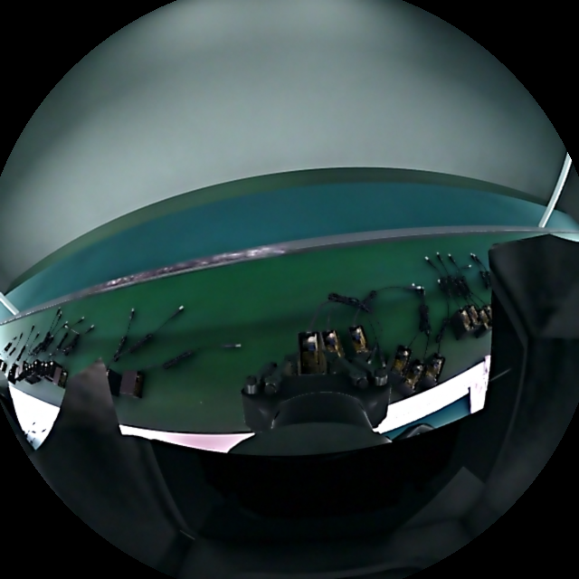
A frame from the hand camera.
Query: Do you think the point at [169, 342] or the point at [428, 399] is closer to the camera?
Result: the point at [428, 399]
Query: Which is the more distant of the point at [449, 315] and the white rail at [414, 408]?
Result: the point at [449, 315]
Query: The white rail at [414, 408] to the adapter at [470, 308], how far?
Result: about 242 mm
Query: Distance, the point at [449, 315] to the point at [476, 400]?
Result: about 186 mm
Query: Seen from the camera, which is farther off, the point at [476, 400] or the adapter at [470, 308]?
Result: the adapter at [470, 308]
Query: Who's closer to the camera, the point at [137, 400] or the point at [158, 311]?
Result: the point at [137, 400]
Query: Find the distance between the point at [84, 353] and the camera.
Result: about 354 mm
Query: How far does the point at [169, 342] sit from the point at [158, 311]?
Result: about 96 mm
